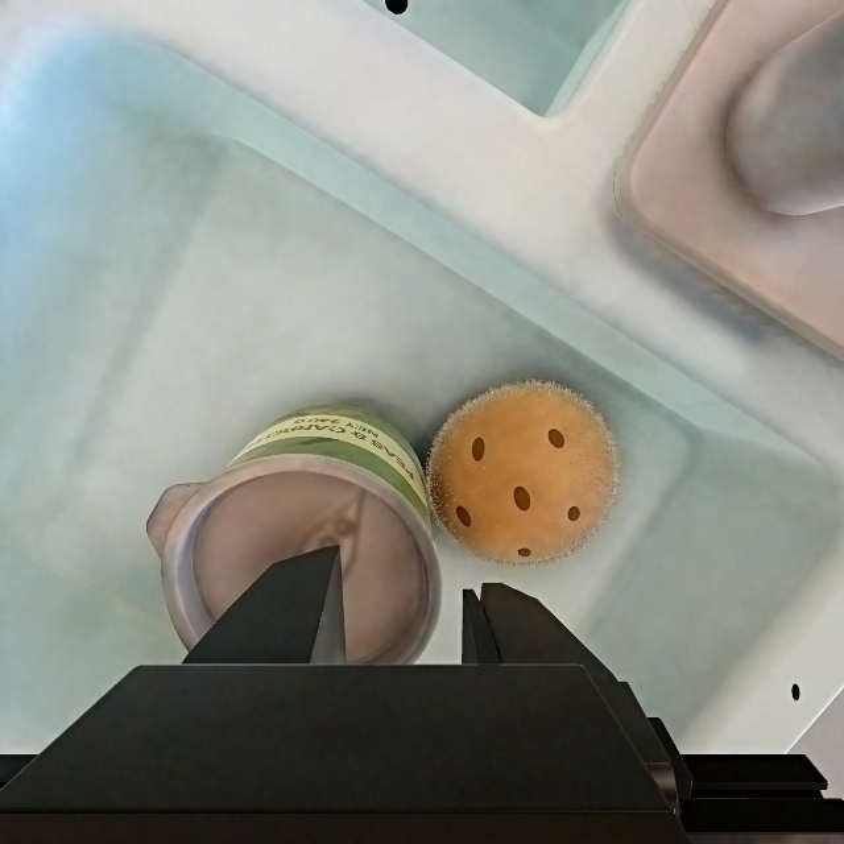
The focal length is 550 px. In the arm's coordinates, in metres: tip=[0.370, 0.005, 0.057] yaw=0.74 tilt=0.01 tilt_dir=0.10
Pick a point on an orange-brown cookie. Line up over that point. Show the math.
Orange-brown cookie: pixel (530, 449)
Going straight down, the gripper lands at: (406, 547)
Gap right in the picture ≈ 0.034 m
Gap up in the picture ≈ 0.018 m
Picture right, in the arm's axes = (cos(yaw), sin(yaw)) = (cos(0.74), sin(0.74)) = (0.738, 0.674)
Picture up, in the arm's axes = (-sin(yaw), cos(yaw)) = (-0.674, 0.738)
Move = gap right × picture right + gap up × picture up = 0.034 × (0.738, 0.674) + 0.018 × (-0.674, 0.738) = (0.013, 0.036) m
Target = tip + move = (0.370, 0.005) + (0.013, 0.036) = (0.383, 0.041) m
Distance to move = √(0.013² + 0.036²) = 0.038 m
Lined up before moving (within 0.02 m)? 0.038 ≥ 0.02, so no
